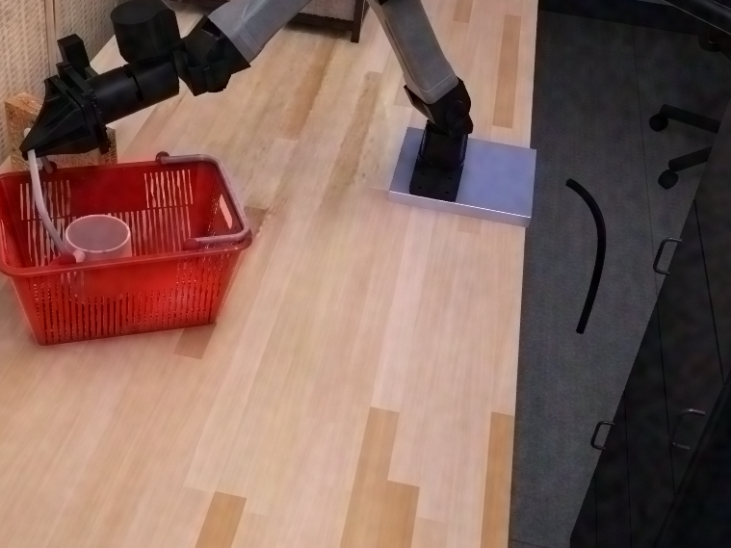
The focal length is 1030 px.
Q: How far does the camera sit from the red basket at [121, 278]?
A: 1.13 meters
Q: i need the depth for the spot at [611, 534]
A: 1.62 meters
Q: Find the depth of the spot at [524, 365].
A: 2.45 meters
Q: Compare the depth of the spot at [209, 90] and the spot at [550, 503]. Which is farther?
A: The spot at [550, 503]
